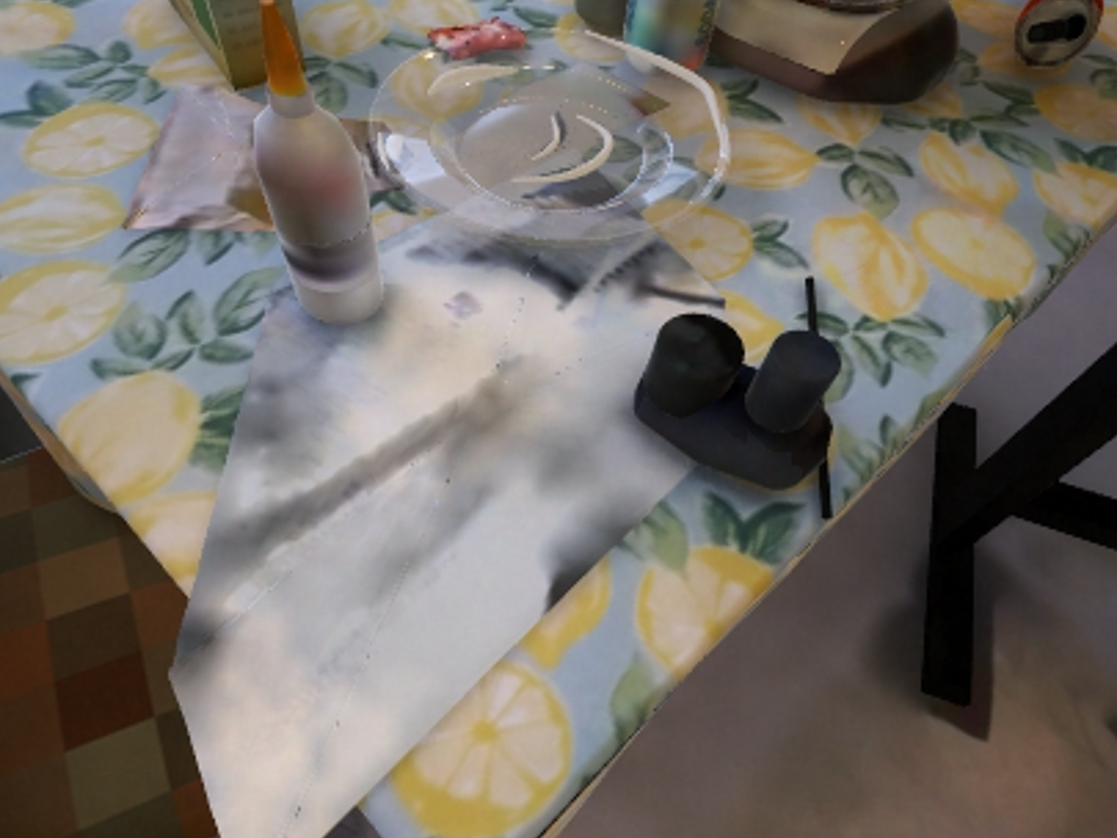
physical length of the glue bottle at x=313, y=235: 0.110 meters.
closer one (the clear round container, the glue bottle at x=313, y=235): The glue bottle.
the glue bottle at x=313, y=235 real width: 0.046 meters.
